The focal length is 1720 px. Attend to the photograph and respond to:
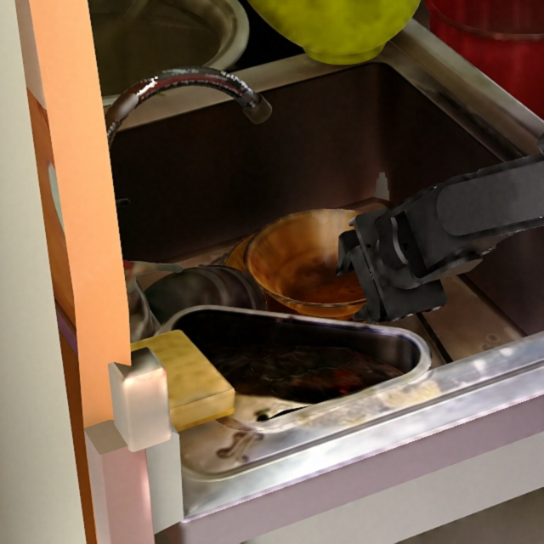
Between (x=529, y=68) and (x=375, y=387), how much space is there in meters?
1.600

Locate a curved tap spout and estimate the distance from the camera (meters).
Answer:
[112,116], 1.430 meters

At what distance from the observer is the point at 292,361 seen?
145.0 cm

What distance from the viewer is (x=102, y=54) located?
205.8cm

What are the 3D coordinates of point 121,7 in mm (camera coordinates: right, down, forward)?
(-190, -333, 2159)

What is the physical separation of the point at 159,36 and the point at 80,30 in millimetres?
1070

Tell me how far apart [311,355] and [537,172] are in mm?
254

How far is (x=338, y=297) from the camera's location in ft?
5.779

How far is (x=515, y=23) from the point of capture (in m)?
3.195

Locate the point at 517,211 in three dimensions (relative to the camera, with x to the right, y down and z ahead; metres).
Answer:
(0.198, -0.049, 1.385)

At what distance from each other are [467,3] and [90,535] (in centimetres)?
193.0

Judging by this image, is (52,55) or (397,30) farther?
(397,30)

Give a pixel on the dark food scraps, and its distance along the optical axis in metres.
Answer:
[288, 360], 1.451 metres

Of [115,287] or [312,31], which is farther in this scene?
[312,31]

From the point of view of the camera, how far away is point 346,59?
1.860 metres

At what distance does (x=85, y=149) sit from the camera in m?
1.072

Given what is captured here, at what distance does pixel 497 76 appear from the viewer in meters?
2.931

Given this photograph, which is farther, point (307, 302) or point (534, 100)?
point (534, 100)

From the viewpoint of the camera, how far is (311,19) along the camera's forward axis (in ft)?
5.848

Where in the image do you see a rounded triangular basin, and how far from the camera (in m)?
(233, 326), 1.507 m
